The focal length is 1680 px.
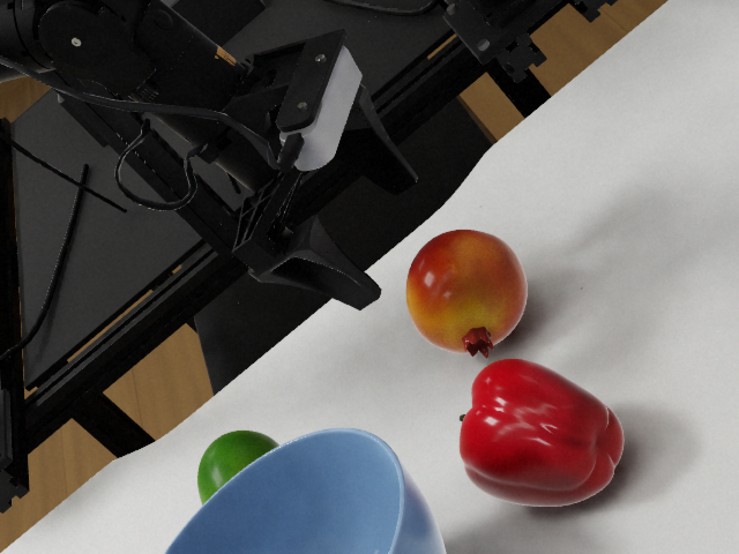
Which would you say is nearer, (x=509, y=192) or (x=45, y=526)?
(x=509, y=192)

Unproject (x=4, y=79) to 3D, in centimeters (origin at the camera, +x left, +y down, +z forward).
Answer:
(21.9, -11.9, 100.6)

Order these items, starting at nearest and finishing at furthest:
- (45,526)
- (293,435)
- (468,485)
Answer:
1. (468,485)
2. (293,435)
3. (45,526)

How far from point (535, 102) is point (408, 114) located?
0.206 meters

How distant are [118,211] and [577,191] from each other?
24.13 inches

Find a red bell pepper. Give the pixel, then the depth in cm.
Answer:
[573,441], 89.3 cm

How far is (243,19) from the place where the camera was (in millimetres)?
1754

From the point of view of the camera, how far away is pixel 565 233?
1.129 metres

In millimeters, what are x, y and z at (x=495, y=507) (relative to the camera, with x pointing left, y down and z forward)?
(-74, 134, 976)

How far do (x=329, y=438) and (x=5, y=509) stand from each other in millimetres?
490

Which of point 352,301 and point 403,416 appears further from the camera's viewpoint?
point 403,416

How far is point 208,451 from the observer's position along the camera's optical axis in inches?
42.91

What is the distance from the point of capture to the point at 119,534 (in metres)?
1.240

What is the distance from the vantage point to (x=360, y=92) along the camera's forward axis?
3.481ft

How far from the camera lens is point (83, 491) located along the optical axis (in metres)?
1.325

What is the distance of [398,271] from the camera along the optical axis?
1.239 metres

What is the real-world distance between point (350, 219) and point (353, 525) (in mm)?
902

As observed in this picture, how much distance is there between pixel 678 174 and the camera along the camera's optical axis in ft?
3.575
